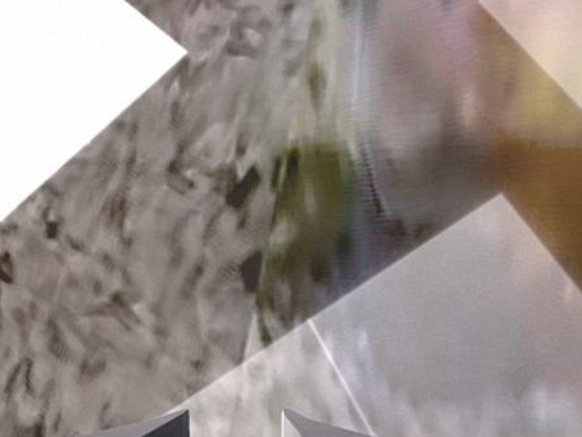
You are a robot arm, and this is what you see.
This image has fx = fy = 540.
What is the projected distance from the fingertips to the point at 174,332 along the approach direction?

0.122 metres

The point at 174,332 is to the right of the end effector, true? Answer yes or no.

no

